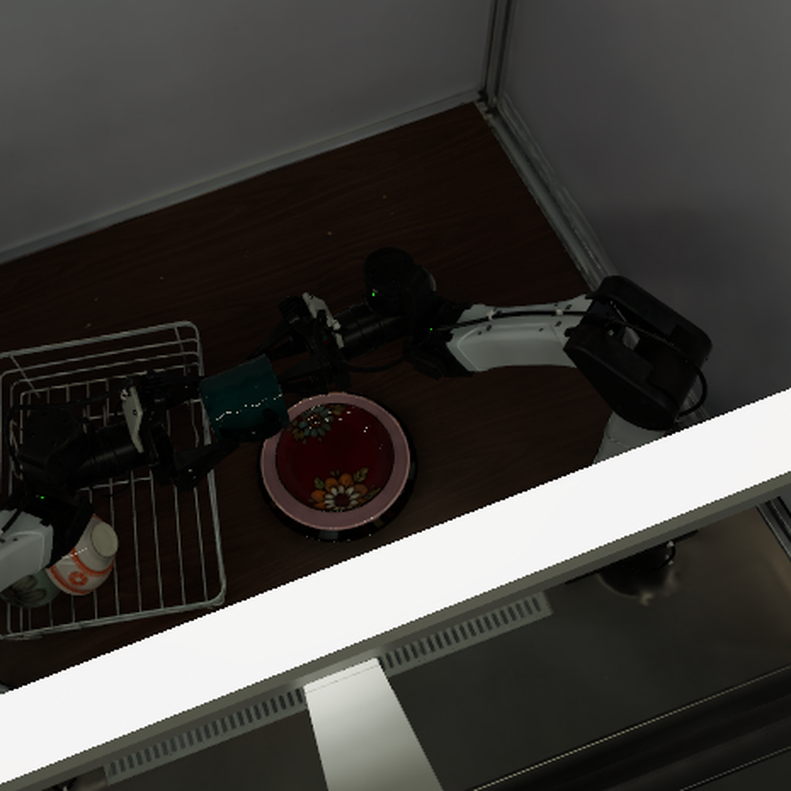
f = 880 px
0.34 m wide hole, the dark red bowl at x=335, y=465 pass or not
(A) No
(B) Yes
(B)
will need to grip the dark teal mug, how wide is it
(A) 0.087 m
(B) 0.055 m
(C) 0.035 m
(A)
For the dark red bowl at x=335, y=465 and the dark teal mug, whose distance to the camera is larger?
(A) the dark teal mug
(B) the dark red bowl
(B)
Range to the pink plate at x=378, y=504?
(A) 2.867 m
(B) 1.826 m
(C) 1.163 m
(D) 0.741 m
(C)
